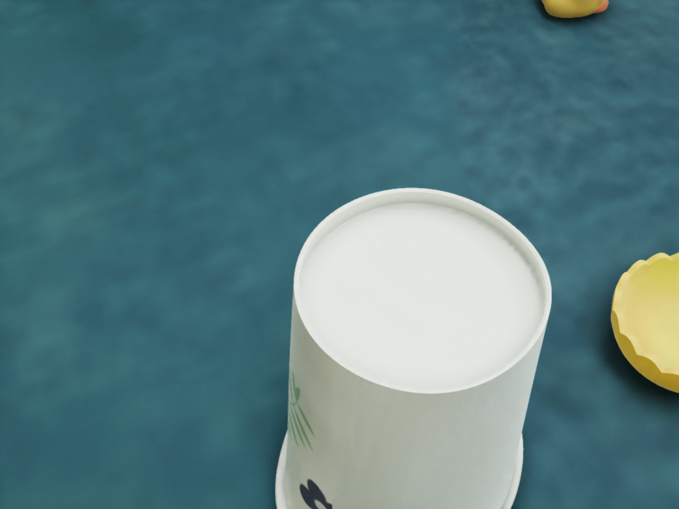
Q: The point at [371, 287] and the point at [649, 340]: which is further from the camera?
A: The point at [649, 340]
Q: Checking: how far is the white paper cup at [390, 348] from my camera right now?
A: About 0.154 meters
Q: What's the camera's distance to the point at [479, 438]?
A: About 0.164 meters
Q: depth from camera for the point at [386, 422]
A: About 0.151 meters
Q: Estimate the camera's range to the point at [481, 456].
A: About 0.173 meters
Q: Let me know the depth of the point at [309, 351].
A: About 0.155 meters
Q: Estimate the camera's range to the point at [514, 256].
A: About 0.168 meters
Q: Report the point-to-point distance between the white paper cup at [390, 348] and the point at [481, 456].
A: About 0.039 meters
